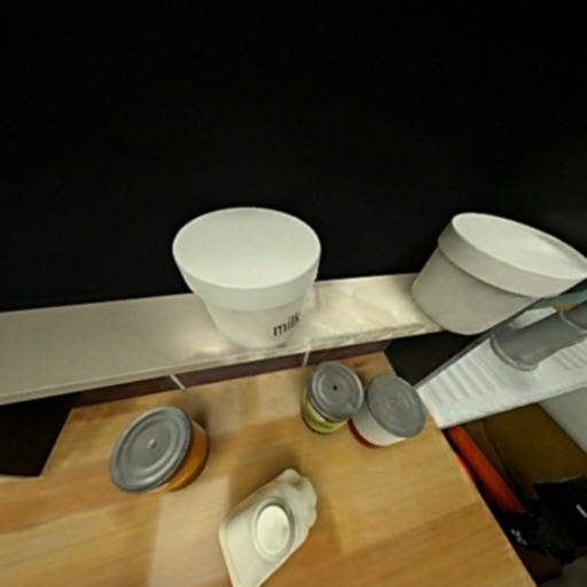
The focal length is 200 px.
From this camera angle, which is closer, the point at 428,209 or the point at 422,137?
the point at 422,137

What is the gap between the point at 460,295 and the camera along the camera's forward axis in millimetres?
97

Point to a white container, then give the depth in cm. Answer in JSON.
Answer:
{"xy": [243, 275], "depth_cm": 6.2}

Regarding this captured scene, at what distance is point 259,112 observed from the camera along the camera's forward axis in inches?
2.86

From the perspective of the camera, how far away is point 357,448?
17.9cm

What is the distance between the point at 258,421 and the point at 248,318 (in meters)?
0.160

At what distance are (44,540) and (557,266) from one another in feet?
1.064

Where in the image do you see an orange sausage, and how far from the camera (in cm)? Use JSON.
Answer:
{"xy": [456, 432], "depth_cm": 29.7}

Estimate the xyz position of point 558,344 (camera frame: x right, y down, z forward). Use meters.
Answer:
(0.285, 0.055, 0.214)

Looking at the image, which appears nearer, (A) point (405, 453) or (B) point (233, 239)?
(B) point (233, 239)

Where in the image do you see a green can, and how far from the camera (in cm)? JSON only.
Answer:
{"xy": [334, 404], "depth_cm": 14.7}

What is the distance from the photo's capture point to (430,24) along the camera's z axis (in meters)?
0.066

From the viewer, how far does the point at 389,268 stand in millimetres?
149

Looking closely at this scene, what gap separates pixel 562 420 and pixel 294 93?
59.1 cm

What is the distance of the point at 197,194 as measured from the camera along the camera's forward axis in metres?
0.087

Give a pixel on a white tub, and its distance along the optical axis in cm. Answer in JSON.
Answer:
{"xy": [498, 257], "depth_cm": 8.0}

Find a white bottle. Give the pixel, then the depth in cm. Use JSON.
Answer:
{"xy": [237, 534], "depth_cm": 9.3}

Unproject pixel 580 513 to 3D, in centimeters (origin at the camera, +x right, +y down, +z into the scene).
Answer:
(27.0, 20.7, 18.8)

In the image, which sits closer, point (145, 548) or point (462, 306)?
point (462, 306)

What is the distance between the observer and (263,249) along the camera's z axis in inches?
2.84

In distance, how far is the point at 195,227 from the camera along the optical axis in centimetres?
7.8

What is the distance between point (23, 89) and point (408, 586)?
303mm
